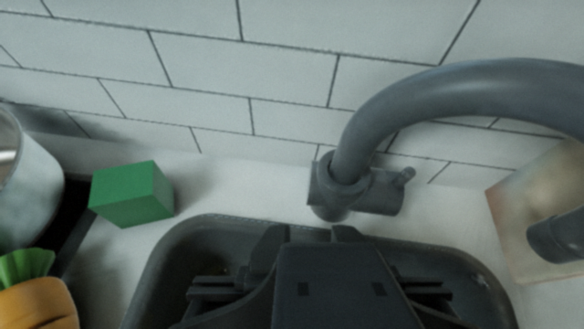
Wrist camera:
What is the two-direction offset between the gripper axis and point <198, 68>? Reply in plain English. The in-plane displacement from the gripper axis to point <198, 68> amounts to 63 millimetres left and 94 millimetres up.
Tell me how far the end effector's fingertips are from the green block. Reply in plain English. Approximately 102 millimetres.
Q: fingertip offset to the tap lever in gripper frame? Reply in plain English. Go 56 millimetres right, 15 millimetres up and 28 millimetres forward.
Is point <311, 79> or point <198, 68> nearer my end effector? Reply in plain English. I'd say point <311, 79>.
